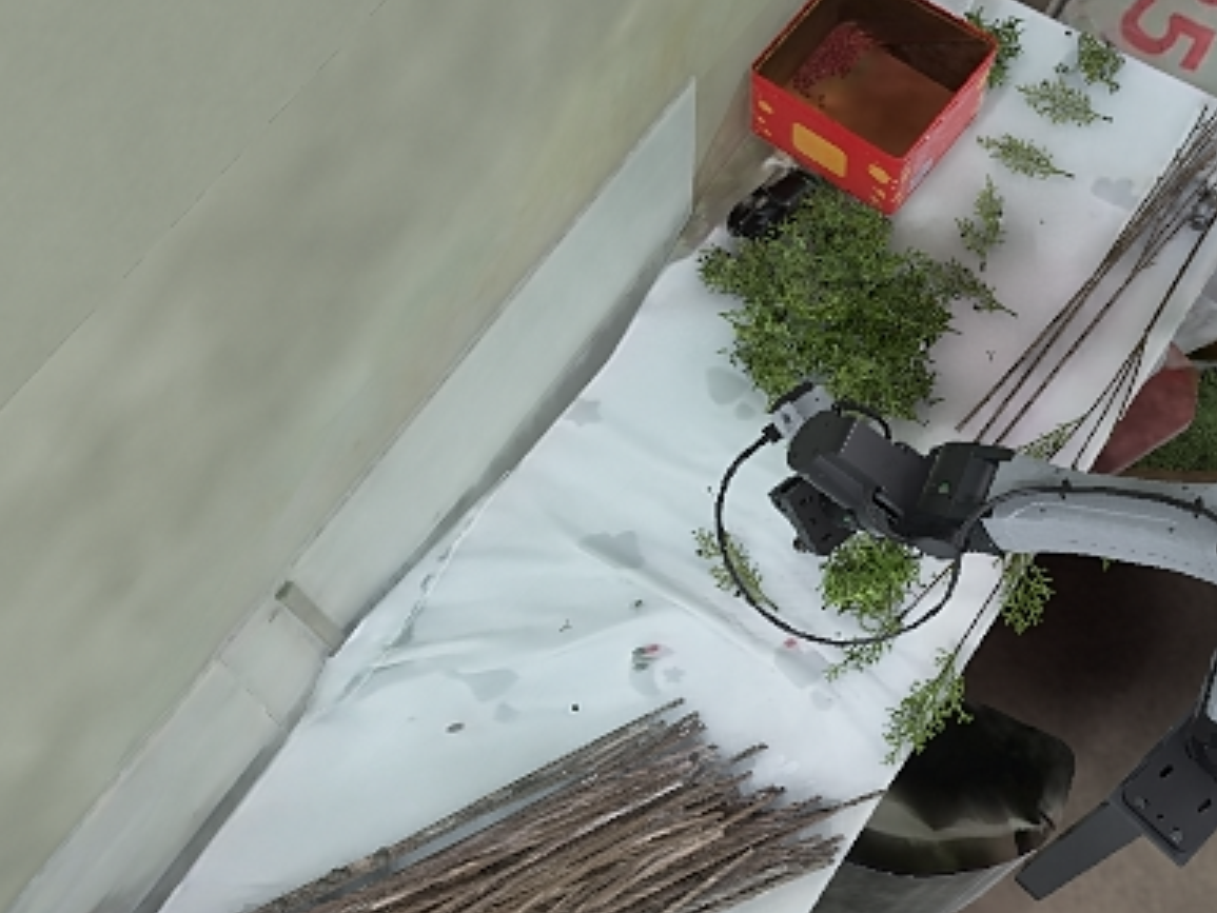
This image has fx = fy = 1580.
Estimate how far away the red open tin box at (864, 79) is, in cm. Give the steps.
Actual span ≈ 22.2 cm
Opposite edges: (784, 28), (957, 138)
Span in pixels = sqrt((957 - 784)^2 + (138 - 28)^2) = 205 px
Depth = focal length * actual span / span in pixels = 1580 * 22.2 / 205 = 171.1 cm
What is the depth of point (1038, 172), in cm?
168.9
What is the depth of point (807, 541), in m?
1.345
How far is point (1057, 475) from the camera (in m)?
1.143
